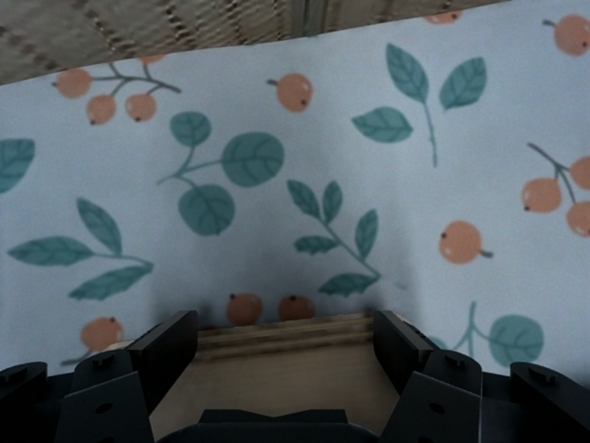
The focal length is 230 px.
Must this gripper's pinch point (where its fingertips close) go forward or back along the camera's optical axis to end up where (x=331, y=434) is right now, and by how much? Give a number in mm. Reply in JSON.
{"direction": "back", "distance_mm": 72}

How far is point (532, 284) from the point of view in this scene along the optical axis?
12.8 centimetres

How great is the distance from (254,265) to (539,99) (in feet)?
0.616

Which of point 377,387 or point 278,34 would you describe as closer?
point 377,387

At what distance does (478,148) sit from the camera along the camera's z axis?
12.9cm

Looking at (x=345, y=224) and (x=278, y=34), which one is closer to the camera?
(x=345, y=224)

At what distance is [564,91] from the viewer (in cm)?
12.9

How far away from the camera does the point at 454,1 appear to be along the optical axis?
286mm

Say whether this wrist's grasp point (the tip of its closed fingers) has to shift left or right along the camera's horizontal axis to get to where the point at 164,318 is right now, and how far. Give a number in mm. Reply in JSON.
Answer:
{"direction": "left", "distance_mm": 70}

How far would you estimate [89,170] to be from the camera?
5.07 inches

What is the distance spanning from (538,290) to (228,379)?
0.174 m

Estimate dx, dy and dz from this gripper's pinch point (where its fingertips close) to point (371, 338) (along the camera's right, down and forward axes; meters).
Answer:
(0.044, 0.008, 0.002)

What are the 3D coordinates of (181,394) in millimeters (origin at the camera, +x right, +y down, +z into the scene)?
(-50, 77, 100)

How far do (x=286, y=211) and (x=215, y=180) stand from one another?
0.144 feet

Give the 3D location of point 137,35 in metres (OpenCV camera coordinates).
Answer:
(-0.175, -0.206, 0.252)

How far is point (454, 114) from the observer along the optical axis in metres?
0.129

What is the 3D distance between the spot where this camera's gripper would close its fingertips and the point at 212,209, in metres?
0.074

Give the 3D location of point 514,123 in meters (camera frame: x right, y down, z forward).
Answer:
(0.125, -0.056, 0.129)

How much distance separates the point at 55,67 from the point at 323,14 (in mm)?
345

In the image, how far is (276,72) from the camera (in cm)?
12.9

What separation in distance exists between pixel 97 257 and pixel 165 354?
84 millimetres

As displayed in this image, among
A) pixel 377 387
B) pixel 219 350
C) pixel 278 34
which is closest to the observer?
pixel 377 387

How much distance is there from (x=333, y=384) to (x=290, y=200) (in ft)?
0.294

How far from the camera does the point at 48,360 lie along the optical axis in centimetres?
12.8

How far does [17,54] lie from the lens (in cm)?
21.1

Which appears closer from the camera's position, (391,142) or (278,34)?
(391,142)

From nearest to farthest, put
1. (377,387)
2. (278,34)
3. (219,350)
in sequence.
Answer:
(377,387) → (219,350) → (278,34)
